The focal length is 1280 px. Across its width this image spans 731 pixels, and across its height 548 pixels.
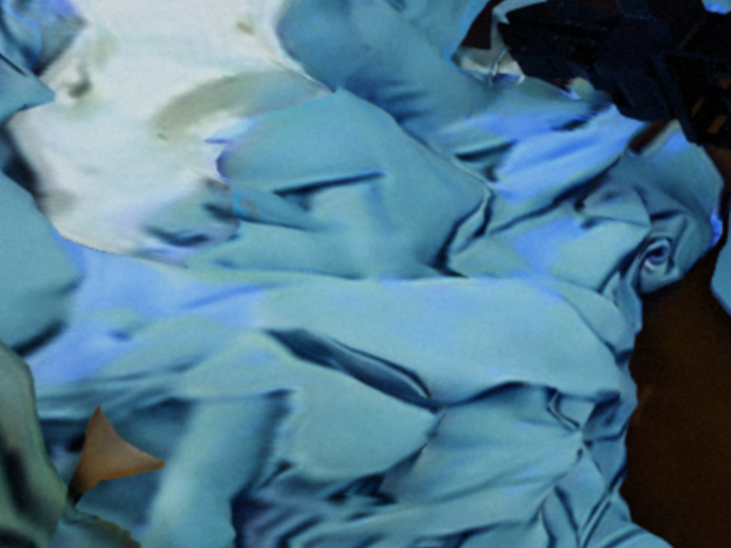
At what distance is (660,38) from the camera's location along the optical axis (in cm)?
85.8

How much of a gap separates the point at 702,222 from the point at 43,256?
1.634 feet

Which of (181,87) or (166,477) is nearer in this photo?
(166,477)

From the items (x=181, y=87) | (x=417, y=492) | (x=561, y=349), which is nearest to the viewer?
(x=417, y=492)

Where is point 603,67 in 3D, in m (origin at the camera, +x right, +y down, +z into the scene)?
(0.173, -0.150, 0.917)

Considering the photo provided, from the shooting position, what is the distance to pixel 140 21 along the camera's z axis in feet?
3.261

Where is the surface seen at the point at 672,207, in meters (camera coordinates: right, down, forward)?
(0.238, -0.052, 0.980)

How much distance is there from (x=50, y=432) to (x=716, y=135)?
0.505m

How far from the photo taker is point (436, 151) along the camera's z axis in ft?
3.220

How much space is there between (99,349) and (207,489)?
11.3 cm

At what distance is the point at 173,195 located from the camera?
917mm

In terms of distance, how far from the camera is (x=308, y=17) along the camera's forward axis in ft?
3.332

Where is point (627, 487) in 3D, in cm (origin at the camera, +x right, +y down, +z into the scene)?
(18.5, 15.1, 89.5)

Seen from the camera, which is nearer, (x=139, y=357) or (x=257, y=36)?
(x=139, y=357)

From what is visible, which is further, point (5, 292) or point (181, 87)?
point (181, 87)

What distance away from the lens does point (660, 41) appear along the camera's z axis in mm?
861

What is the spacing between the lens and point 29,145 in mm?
978

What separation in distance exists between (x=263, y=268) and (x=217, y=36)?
23.6cm

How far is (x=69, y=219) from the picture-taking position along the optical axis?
93.8cm

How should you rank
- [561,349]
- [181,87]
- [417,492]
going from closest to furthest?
[417,492]
[561,349]
[181,87]

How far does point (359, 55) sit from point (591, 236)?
25.5cm

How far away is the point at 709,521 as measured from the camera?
0.876 meters

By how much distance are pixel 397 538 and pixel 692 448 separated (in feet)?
0.828
